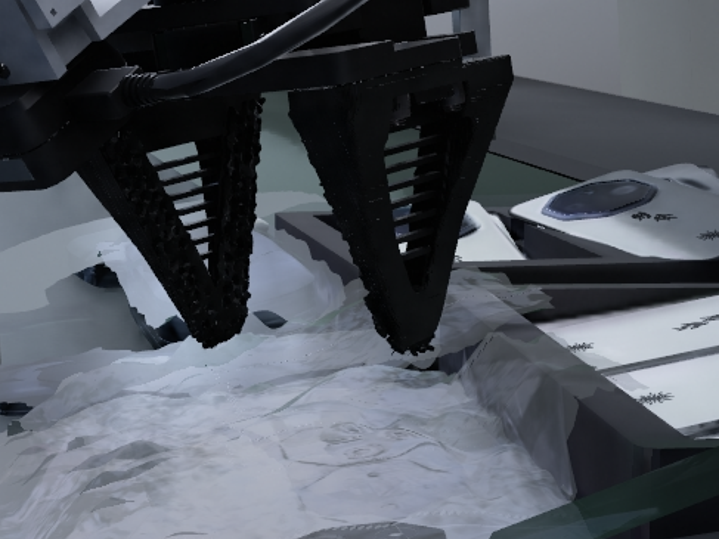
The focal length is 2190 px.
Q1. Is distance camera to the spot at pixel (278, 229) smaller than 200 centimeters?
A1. yes

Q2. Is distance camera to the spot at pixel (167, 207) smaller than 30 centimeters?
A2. no

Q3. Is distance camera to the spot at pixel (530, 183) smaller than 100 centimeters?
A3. no

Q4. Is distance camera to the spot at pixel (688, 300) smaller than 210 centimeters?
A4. yes

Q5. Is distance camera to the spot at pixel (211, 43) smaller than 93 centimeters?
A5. yes

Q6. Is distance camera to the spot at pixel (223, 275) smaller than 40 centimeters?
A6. no

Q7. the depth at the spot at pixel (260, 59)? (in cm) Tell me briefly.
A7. It's 50.6 centimeters away.

